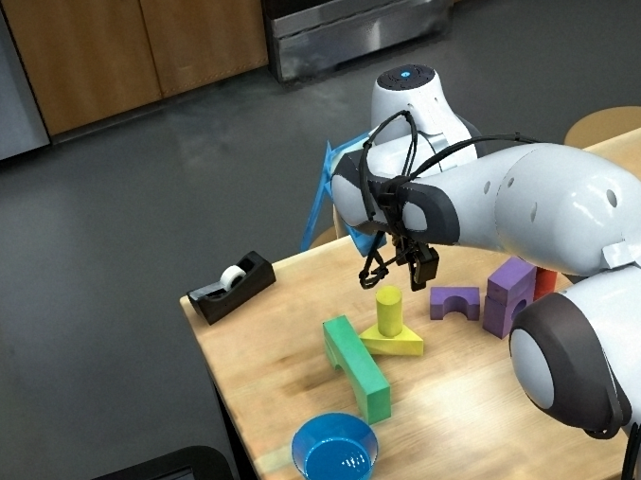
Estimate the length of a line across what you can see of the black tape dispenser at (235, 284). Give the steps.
Real size ≈ 15.0 cm
Edge pixels: (195, 311), (270, 263)
Size in pixels = √((270 − 195)² + (311 − 263)²) = 89 px
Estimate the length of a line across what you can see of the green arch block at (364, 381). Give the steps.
Real size ≈ 16.9 cm
Edge pixels: (328, 321), (386, 418)
Size in pixels = √((386 − 328)² + (418 − 321)²) = 113 px
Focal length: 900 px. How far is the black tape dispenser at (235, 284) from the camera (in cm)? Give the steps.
Depth = focal length × real size / size in pixels = 900 × 15.0 / 89 = 151.7 cm
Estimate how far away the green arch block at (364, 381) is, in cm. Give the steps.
Depth = focal length × real size / size in pixels = 900 × 16.9 / 113 = 134.6 cm
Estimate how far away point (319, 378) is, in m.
1.390
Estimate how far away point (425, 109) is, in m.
1.039
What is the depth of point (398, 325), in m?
1.361
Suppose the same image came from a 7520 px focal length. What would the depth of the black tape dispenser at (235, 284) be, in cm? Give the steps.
Depth = focal length × real size / size in pixels = 7520 × 15.0 / 89 = 1267.4 cm
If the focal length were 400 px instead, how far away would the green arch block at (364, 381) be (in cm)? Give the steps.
Depth = focal length × real size / size in pixels = 400 × 16.9 / 113 = 59.8 cm
